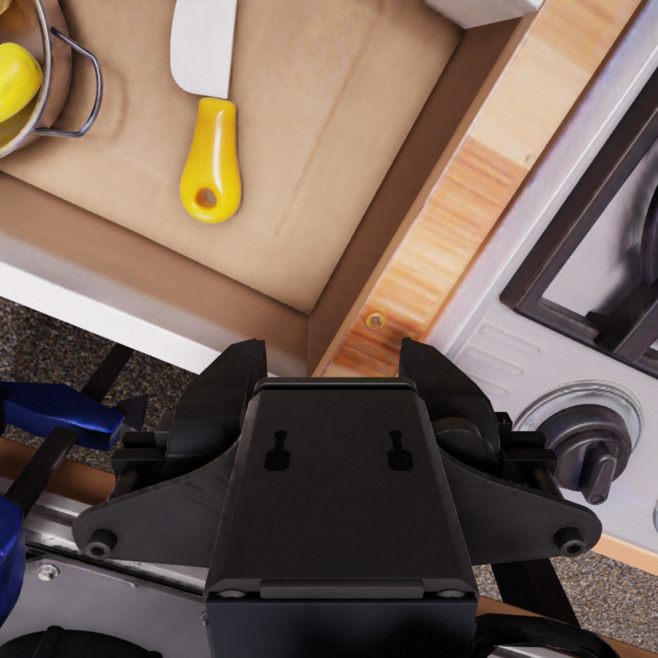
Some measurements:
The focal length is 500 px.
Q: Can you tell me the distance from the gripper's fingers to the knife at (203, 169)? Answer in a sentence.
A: Distance is 12.1 centimeters.
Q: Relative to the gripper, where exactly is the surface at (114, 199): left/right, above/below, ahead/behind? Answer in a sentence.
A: The move is 10.4 centimeters left, 2.7 centimeters up and 11.3 centimeters forward.
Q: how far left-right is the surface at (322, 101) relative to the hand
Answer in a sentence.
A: I'd say 0.4 centimeters left.
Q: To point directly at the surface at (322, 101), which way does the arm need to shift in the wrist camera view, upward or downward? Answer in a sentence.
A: Move up in the image.
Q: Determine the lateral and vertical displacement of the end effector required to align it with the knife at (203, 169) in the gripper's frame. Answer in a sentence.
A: To line the gripper up with the knife at (203, 169) in its own frame, it should move 5.6 centimeters left and 4.3 centimeters up.
